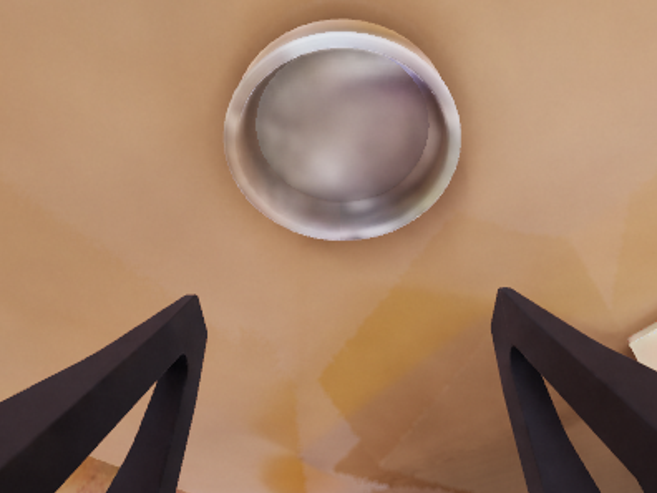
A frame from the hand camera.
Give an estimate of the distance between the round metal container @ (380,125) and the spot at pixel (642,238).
My estimate is 14.0 cm.
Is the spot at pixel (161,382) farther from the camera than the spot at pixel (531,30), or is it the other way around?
That would be the spot at pixel (531,30).
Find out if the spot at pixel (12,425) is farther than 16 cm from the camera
no
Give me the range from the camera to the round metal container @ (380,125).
17.1 cm, roughly.
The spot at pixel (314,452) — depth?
Depth: 36.0 cm.
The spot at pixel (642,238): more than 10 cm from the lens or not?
yes
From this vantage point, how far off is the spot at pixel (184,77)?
The depth is 16.5 cm.
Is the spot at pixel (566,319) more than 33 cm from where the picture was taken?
no
